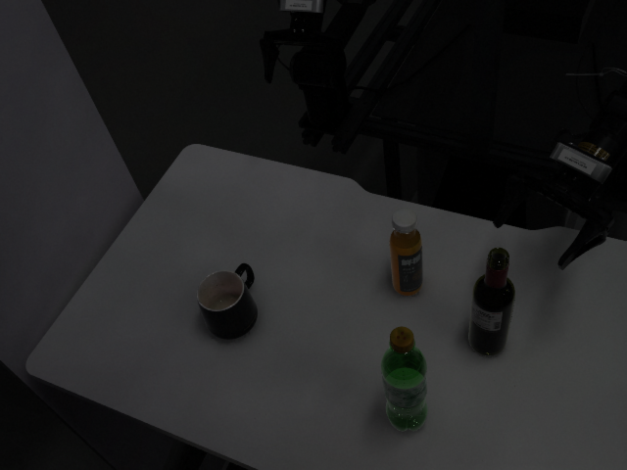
[request] Is the mug seen at (219,297) farther from the camera than the spot at (308,434), or is it the other way around?
[reply] The mug seen at (219,297).
[request] what's the real distance the green soda bottle seen at (401,402) to the orange juice bottle seen at (407,274)
[reply] 250 mm.
[request] For this image, determine the depth of the red wine bottle seen at (486,343).
[reply] 1024 mm.
[request] The green soda bottle seen at (401,402) vs the spot at (414,264), which is nearer the lens?
[reply] The green soda bottle seen at (401,402).
[request] Camera-to-spot at (370,446) range?
[reply] 997 mm.
